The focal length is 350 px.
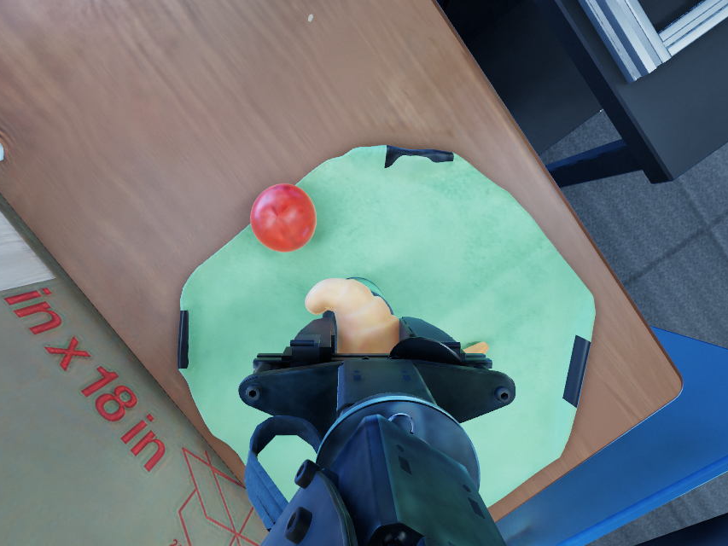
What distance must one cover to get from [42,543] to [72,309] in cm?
14.9

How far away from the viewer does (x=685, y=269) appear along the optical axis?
102.6cm

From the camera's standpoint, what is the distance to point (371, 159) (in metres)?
0.258

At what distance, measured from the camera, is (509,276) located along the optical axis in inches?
10.92

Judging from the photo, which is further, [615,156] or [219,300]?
[615,156]

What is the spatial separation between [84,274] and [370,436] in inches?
11.37

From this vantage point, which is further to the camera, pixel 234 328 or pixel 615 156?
pixel 615 156

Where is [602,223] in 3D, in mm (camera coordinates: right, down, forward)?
(639, -132, 1000)

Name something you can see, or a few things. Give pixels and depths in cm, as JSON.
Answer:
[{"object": "red round toy fruit", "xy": [290, 220], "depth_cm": 22.1}, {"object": "curved toy food", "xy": [370, 329], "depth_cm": 17.9}]

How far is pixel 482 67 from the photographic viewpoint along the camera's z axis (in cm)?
79.5

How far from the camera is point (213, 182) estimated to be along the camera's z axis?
259mm

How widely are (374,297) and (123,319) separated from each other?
0.209m

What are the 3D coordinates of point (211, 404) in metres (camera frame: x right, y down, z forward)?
(-0.122, 0.105, 0.274)

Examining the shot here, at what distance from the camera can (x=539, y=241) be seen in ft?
0.904

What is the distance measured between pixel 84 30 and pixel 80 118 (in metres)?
0.061

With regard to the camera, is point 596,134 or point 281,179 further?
point 596,134

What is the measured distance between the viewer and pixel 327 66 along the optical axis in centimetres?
25.5

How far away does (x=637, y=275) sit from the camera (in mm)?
1020
